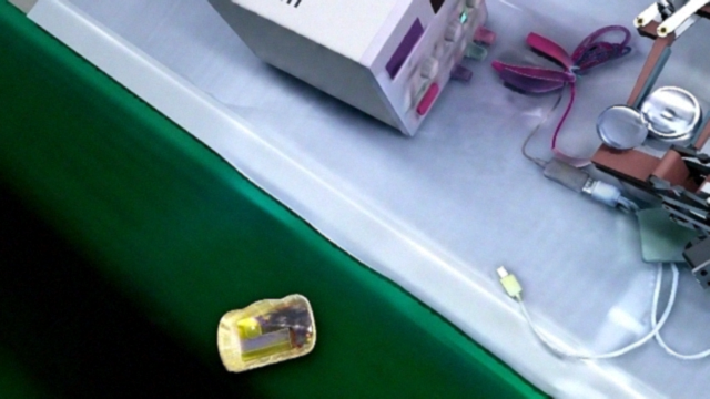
distance camera to the cream open casing @ (296,334):
70 centimetres
the white usb cable @ (515,287) depth estimate:
65 centimetres
nearest pick (pixel (521,83), pixel (665,165)):
Pixel (665,165)
